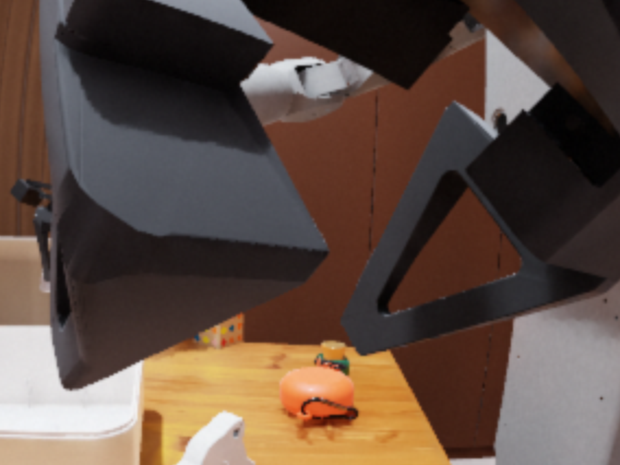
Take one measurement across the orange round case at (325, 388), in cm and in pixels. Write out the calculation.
Real span ≈ 7.6 cm
Edge pixels: (279, 387), (353, 390)
Span in pixels = √((353 - 279)² + (390 - 387)²) = 74 px
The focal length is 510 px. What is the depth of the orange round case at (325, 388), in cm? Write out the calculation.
Depth = focal length · real span / span in pixels = 510 · 7.6 / 74 = 52.4 cm
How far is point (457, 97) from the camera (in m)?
1.535
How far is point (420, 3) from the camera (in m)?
0.078
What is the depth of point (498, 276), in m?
1.655
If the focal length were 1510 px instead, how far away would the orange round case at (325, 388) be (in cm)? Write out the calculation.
Depth = focal length · real span / span in pixels = 1510 · 7.6 / 74 = 155.1 cm
